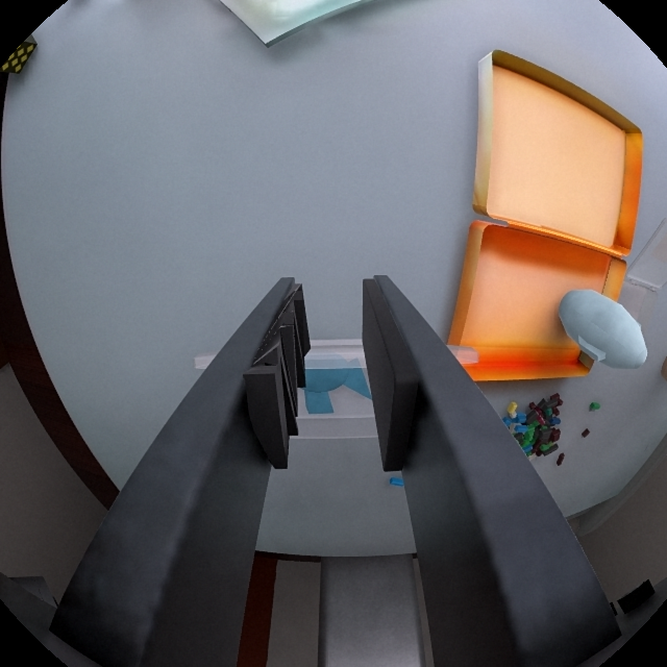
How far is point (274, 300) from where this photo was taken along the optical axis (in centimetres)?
6.0

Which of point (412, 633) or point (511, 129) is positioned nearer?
point (511, 129)

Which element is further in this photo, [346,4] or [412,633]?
[412,633]

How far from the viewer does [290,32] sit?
89mm

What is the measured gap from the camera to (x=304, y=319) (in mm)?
76

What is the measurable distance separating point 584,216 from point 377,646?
0.521 meters

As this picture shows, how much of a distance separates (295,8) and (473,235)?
0.498ft

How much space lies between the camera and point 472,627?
0.012 metres

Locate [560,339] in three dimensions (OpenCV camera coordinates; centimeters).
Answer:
(16.5, 0.4, 17.0)

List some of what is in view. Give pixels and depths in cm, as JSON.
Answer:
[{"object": "orange rectangular container", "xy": [551, 183], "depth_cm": 12.2}, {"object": "pale rounded toy", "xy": [611, 348], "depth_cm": 10.7}]

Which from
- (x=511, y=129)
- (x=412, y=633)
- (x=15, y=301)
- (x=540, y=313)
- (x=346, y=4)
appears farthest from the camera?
(x=15, y=301)

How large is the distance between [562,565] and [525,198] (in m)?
0.175

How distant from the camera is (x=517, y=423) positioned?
20.3 cm

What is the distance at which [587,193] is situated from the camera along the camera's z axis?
0.121 m

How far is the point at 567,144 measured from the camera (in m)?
0.109

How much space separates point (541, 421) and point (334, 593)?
0.373m

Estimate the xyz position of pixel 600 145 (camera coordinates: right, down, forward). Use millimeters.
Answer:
(172, -121, 104)

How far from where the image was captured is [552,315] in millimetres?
161
